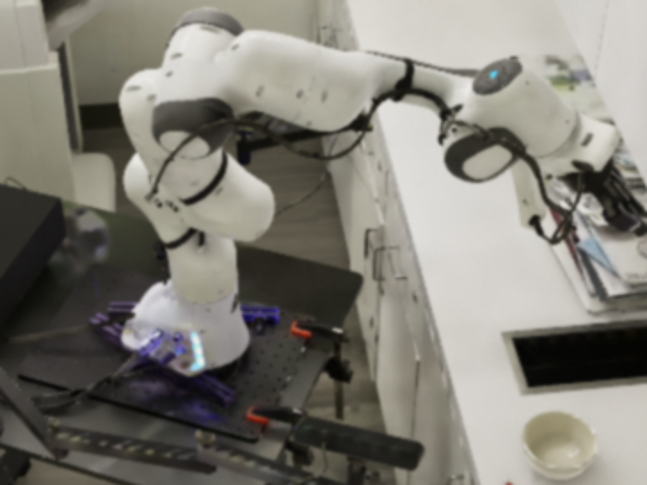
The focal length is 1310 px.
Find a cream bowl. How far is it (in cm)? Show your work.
Position in the image: (575, 448)
Edges: (524, 427), (591, 461)
Size in pixels = sqrt((591 - 524)^2 + (461 - 427)^2) = 75 px
True size: about 12.9 cm
Distance = focal length * true size / size in pixels = 1310 * 12.9 / 75 = 225.3 cm
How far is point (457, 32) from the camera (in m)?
3.31
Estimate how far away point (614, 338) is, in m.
2.54
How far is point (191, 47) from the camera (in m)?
1.76
